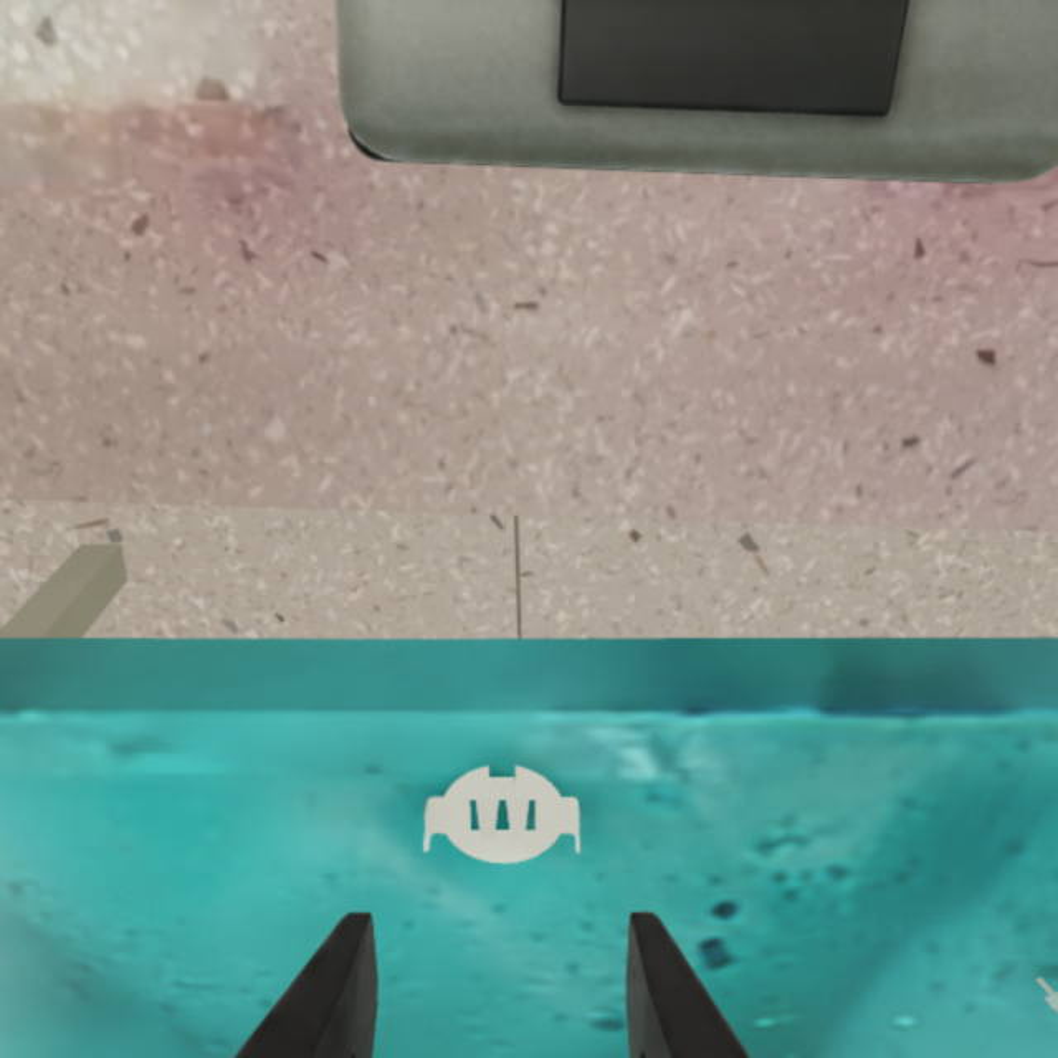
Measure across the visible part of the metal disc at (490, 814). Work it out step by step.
Real size ≈ 2.2 cm
Endpoints: (425, 814), (578, 814)
Apparent size = 578 - 425 = 153 px
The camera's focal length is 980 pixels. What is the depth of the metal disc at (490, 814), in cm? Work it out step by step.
Depth = focal length · real size / apparent size = 980 · 2.2 / 153 = 14.1 cm
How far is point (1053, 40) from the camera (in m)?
0.57
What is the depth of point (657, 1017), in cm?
9.5
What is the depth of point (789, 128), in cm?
59.5
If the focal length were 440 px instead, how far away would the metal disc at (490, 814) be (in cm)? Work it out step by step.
Depth = focal length · real size / apparent size = 440 · 2.2 / 153 = 6.3 cm
